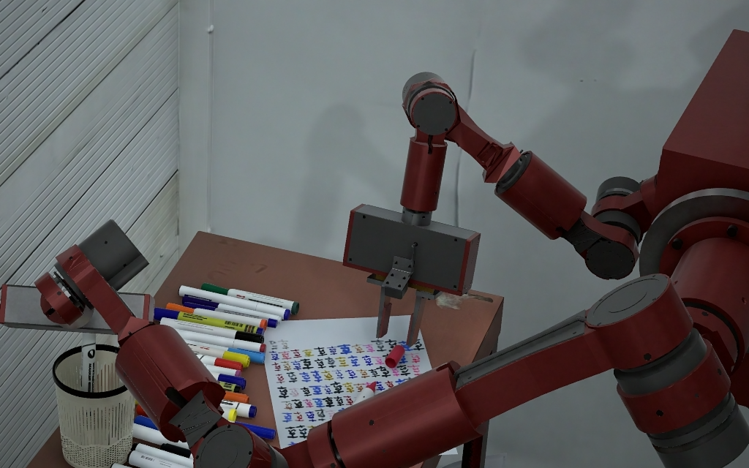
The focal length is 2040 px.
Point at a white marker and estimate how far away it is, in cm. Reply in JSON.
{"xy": [275, 303], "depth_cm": 268.3}
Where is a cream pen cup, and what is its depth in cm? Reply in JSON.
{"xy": [78, 438], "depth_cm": 235.7}
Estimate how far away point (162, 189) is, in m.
3.272
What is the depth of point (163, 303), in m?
2.695
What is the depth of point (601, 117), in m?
3.073
